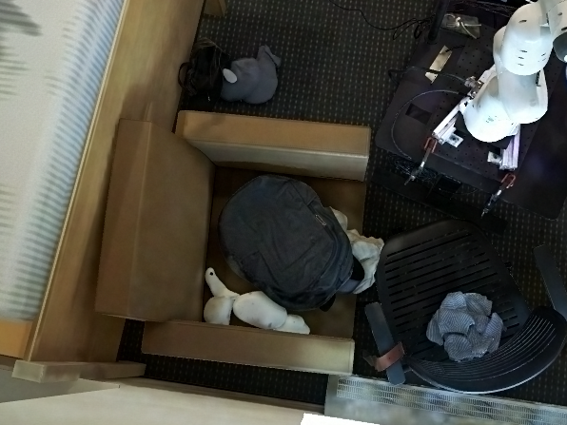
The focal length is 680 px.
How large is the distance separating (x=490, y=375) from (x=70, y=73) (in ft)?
4.428

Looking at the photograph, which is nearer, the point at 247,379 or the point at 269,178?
the point at 269,178

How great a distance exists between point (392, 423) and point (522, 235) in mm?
1063

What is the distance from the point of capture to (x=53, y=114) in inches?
66.47

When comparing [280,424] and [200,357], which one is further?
[200,357]

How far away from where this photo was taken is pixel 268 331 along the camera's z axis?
203.6 centimetres

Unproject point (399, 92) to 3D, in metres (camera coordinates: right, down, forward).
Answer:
(0.361, -0.373, 2.122)

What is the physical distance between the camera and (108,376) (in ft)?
7.322

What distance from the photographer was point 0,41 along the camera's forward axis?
5.670 ft

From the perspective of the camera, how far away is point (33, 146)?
1.664 meters

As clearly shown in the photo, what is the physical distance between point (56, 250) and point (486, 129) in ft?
4.020

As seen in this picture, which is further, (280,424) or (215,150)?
(215,150)

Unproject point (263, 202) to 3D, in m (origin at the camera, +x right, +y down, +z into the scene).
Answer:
(-0.063, -0.034, 2.242)

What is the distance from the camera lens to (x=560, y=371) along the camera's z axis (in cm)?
258.7

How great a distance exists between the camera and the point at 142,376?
2598 millimetres

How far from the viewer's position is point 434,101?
2.110 meters

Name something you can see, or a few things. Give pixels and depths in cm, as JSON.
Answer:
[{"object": "striped shirt", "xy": [457, 317], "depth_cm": 214.8}, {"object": "handbag", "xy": [204, 67], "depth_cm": 262.7}, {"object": "dark gray backpack", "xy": [277, 228], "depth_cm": 221.4}, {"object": "black office chair", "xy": [394, 317], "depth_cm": 223.4}, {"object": "brown strap", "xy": [387, 357], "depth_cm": 197.4}]

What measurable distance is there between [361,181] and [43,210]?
1.128 m
